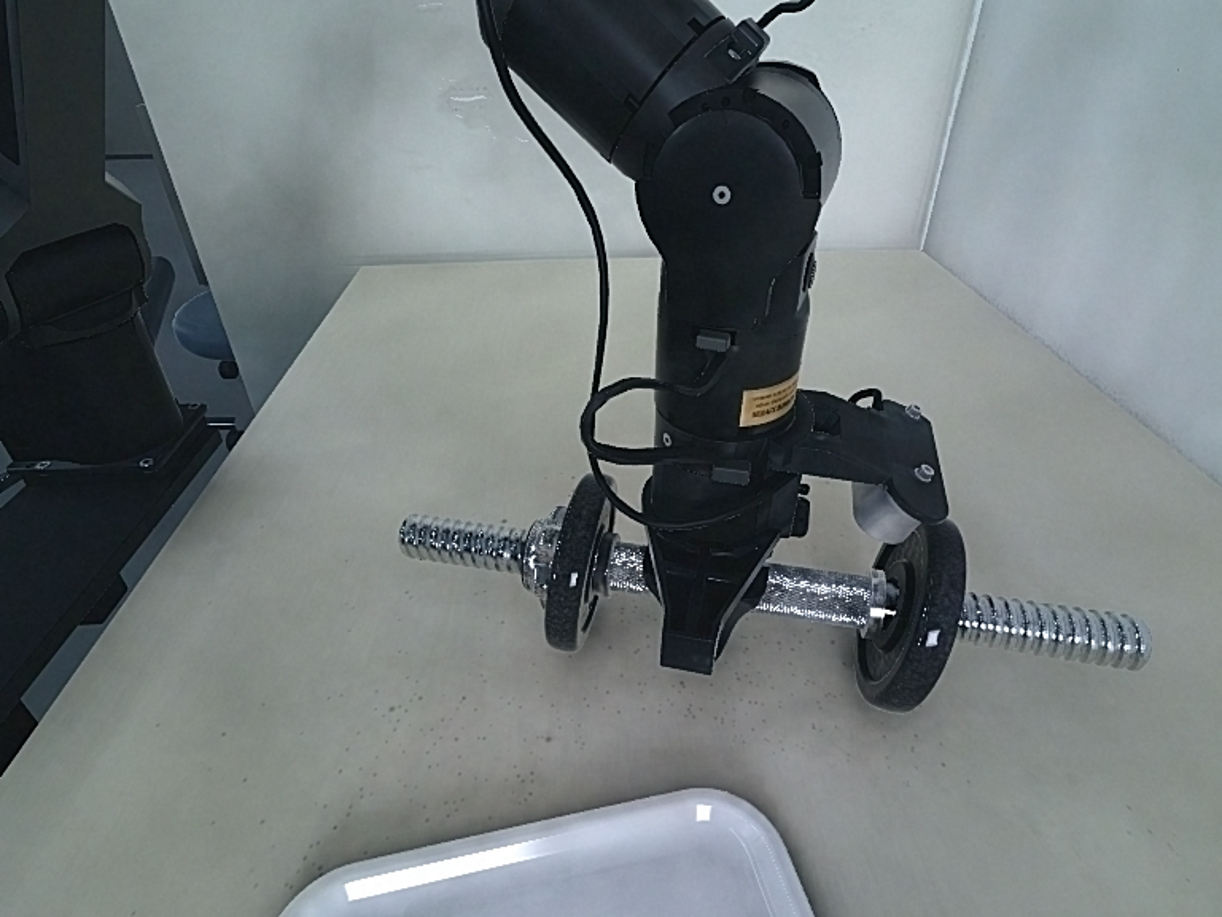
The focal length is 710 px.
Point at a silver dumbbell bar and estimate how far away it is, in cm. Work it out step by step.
Location: (1097, 632)
Opposite edges: (1051, 659), (1059, 605)
Span in the image = √((1059 − 1051)² + (659 − 605)²) = 55 px
Real span ≈ 2.4 cm
Depth = focal length × real span ÷ span in the image = 710 × 2.4 ÷ 55 = 31.0 cm
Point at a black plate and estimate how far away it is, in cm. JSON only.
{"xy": [589, 526], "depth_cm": 32.8}
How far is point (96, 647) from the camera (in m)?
0.389
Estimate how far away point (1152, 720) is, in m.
0.338
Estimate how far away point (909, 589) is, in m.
0.317
